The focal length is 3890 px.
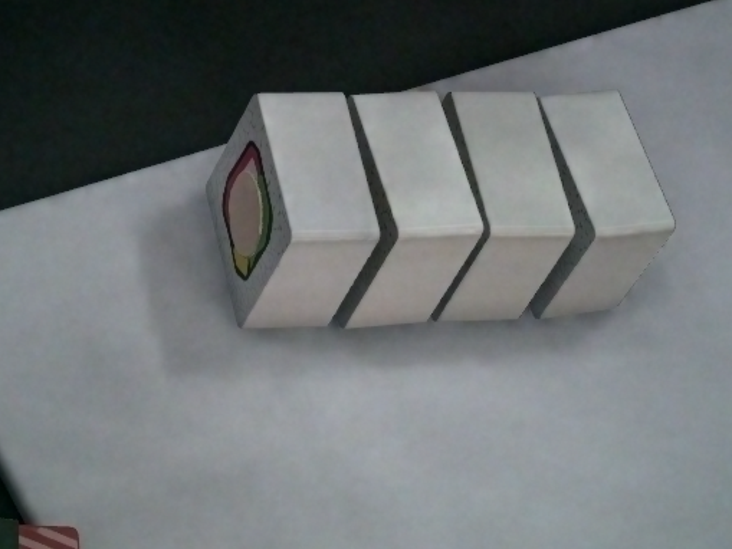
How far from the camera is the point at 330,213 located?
819 mm

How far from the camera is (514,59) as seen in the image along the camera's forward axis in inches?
35.82

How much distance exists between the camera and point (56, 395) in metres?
0.817

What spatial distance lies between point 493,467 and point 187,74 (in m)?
0.118

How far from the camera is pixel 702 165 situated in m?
0.911

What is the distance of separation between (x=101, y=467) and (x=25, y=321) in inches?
1.46

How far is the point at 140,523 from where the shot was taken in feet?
2.650

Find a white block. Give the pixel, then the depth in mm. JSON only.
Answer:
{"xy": [407, 232], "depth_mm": 822}

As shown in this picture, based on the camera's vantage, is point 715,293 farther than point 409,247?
Yes

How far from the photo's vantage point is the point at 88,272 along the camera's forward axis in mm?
837

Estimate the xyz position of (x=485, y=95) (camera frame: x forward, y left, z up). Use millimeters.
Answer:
(851, -26, 39)

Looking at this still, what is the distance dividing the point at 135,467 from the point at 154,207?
0.218ft

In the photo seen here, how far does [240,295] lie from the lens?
84.0 cm

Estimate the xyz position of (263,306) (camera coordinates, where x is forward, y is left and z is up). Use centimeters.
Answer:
(83.4, 2.2, -0.7)

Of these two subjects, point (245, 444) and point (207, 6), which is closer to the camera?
point (245, 444)

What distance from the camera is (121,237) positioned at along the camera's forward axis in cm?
84.4

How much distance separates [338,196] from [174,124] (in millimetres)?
67
